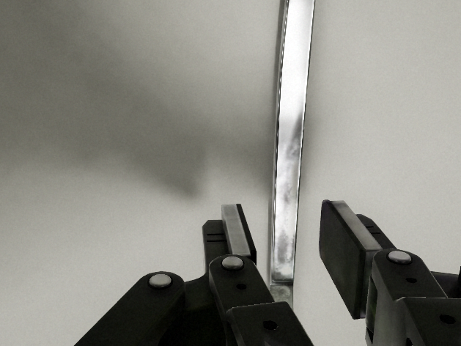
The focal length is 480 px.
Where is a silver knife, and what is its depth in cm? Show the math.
Position in the image: (281, 264)
Endpoints: (274, 150), (302, 152)
Apparent size = √((302 − 274)² + (152 − 150)²) = 28 px
True size ≈ 1.1 cm
Distance from the camera = focal length × true size ÷ apparent size = 480 × 1.1 ÷ 28 = 18.9 cm
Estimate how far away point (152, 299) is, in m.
0.107
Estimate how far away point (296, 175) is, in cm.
18.5
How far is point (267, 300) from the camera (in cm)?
10.4
